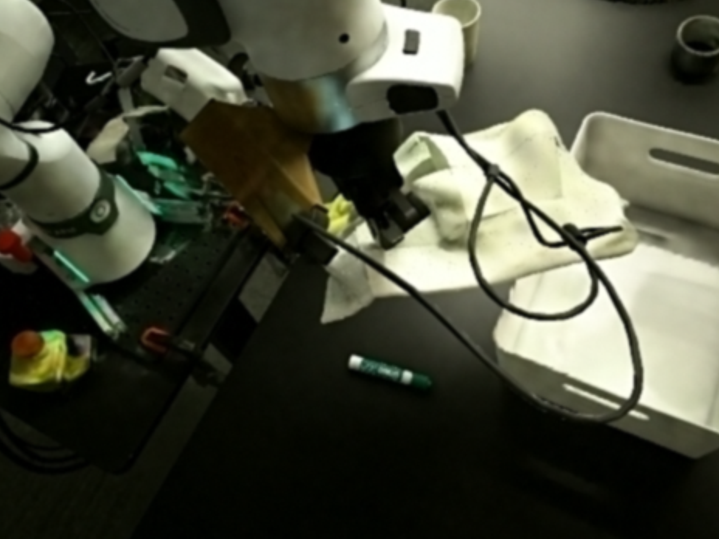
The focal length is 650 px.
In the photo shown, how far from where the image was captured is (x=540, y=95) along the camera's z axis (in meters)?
1.132

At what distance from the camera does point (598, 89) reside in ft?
3.668

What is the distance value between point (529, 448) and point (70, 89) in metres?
1.014

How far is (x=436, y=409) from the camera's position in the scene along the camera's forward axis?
2.959ft

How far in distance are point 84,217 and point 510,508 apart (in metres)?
0.676

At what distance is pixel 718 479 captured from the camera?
2.637 ft

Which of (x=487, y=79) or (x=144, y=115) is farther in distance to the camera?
(x=487, y=79)

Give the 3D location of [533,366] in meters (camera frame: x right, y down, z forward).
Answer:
(0.204, 0.113, 0.754)

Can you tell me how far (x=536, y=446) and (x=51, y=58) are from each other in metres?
1.077

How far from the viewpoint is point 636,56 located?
113.9cm

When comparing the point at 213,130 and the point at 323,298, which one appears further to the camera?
the point at 323,298

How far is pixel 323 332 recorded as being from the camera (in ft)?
3.231

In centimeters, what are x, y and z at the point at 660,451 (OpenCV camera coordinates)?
(39.0, 23.5, 83.0)

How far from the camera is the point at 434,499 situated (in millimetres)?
847

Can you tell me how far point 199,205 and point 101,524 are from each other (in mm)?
1031

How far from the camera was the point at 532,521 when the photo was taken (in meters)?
0.816

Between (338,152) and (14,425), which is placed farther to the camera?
(14,425)

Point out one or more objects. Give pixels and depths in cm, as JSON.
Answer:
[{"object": "green marker pen", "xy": [372, 366], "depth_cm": 92.7}]
